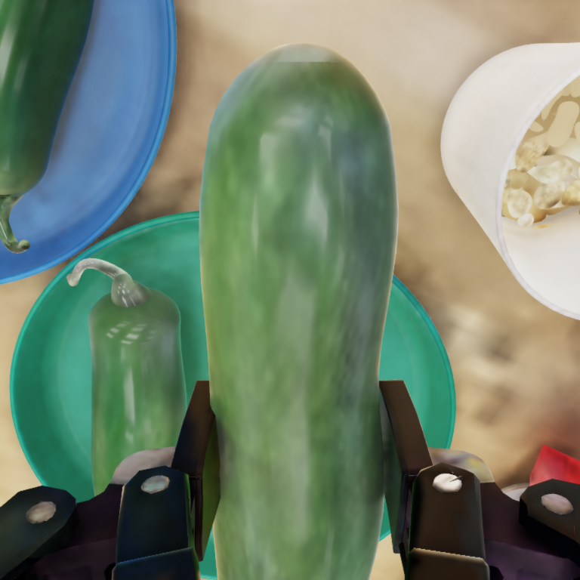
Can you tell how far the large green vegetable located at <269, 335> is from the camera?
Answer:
11.6 centimetres
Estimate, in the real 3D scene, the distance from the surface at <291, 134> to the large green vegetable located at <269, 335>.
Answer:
3.8 centimetres
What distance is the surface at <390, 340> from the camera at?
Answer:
25.8 centimetres
